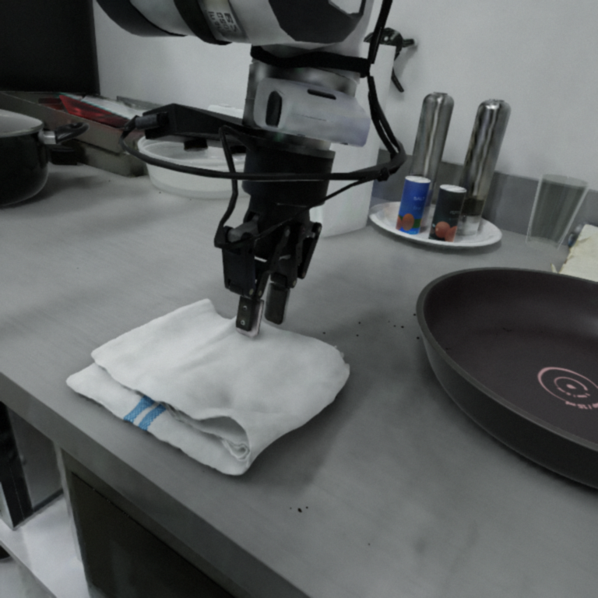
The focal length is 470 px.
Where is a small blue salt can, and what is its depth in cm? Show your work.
Position in the image: (413, 218)
Edge pixels: (400, 202), (424, 207)
Size in pixels = sqrt((424 - 400)**2 + (207 - 202)**2) = 25 px
True size ~ 4.0 cm
Depth = focal length * true size / size in pixels = 470 * 4.0 / 25 = 75.2 cm
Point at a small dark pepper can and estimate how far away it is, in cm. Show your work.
Position in the image: (452, 205)
Edge pixels: (434, 210), (460, 216)
Size in pixels = sqrt((460 - 434)**2 + (216 - 210)**2) = 27 px
True size ~ 4.1 cm
Depth = focal length * true size / size in pixels = 470 * 4.1 / 27 = 71.4 cm
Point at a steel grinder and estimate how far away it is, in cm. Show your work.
Position in the image: (441, 113)
Edge pixels: (412, 155), (441, 161)
Size in pixels = sqrt((441 - 412)**2 + (161 - 155)**2) = 30 px
True size ~ 5.0 cm
Depth = focal length * true size / size in pixels = 470 * 5.0 / 30 = 78.3 cm
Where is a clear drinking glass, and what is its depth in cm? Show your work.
Position in the image: (546, 213)
Edge pixels: (547, 251), (566, 176)
Size in pixels = sqrt((566 - 547)**2 + (251 - 176)**2) = 77 px
True size ~ 13.1 cm
Depth = focal length * true size / size in pixels = 470 * 13.1 / 77 = 80.0 cm
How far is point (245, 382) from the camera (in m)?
0.371
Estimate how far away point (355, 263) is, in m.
0.674
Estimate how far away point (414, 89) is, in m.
0.903
